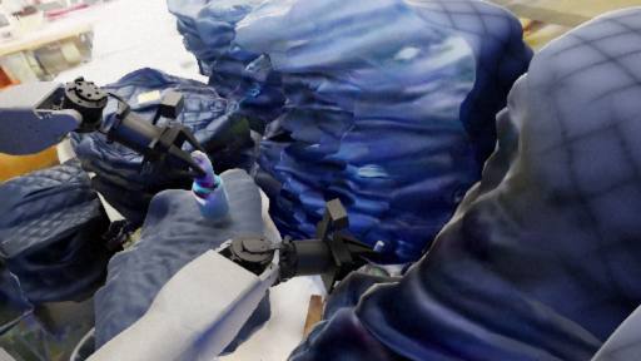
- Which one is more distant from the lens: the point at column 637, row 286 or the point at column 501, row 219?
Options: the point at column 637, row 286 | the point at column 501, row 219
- the point at column 501, row 219
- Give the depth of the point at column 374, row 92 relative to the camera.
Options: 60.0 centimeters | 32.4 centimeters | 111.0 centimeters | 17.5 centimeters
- 60.0 centimeters
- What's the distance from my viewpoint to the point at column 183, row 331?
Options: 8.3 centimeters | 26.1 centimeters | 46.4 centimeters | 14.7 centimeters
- 46.4 centimeters
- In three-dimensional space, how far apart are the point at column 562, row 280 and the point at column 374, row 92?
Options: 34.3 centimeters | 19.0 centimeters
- 34.3 centimeters
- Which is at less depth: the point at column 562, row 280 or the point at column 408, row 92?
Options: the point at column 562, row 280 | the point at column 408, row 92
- the point at column 562, row 280
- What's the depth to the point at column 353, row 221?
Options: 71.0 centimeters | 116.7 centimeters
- 71.0 centimeters
